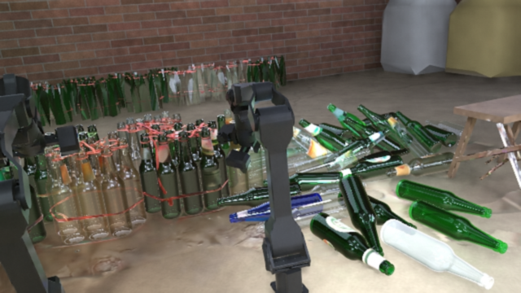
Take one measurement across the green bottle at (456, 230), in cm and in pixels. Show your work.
Physical span ≈ 6.0 cm
Endpoints: (453, 239), (463, 217)
Span in pixels = sqrt((463 - 453)^2 + (239 - 217)^2) = 24 px
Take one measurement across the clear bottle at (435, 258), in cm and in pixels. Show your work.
Physical span ≈ 6.6 cm
Endpoints: (430, 269), (444, 242)
Span in pixels = sqrt((444 - 430)^2 + (269 - 242)^2) = 30 px
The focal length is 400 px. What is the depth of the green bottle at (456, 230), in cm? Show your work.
Depth = focal length * physical span / span in pixels = 400 * 6.0 / 24 = 100.0 cm
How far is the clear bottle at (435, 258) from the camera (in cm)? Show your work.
Depth = focal length * physical span / span in pixels = 400 * 6.6 / 30 = 88.0 cm
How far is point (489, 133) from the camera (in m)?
1.820
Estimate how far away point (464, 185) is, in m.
1.309
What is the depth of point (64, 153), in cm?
89.0
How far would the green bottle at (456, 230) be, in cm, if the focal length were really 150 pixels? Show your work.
Depth = focal length * physical span / span in pixels = 150 * 6.0 / 24 = 37.5 cm
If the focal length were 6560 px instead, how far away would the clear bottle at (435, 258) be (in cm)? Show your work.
Depth = focal length * physical span / span in pixels = 6560 * 6.6 / 30 = 1443.2 cm
